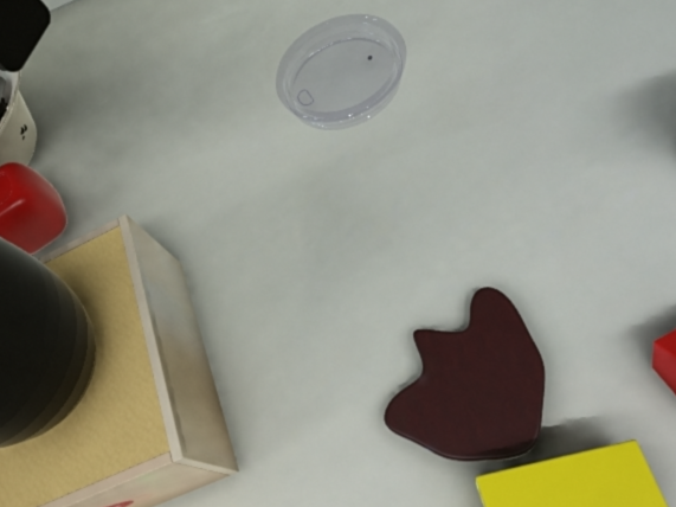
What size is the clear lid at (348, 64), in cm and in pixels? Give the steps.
Physical size ≈ 8.1 cm
Edge pixels: (297, 117), (390, 23)
Apparent size = √((390 - 297)² + (117 - 23)²) = 132 px
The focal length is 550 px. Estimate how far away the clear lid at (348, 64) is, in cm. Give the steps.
Distance = focal length · physical size / apparent size = 550 · 8.1 / 132 = 33.8 cm
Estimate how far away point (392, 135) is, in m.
0.326
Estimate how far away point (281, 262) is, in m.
0.319
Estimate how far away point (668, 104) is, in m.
0.280
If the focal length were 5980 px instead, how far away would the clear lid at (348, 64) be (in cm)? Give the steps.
Distance = focal length · physical size / apparent size = 5980 · 8.1 / 132 = 367.0 cm
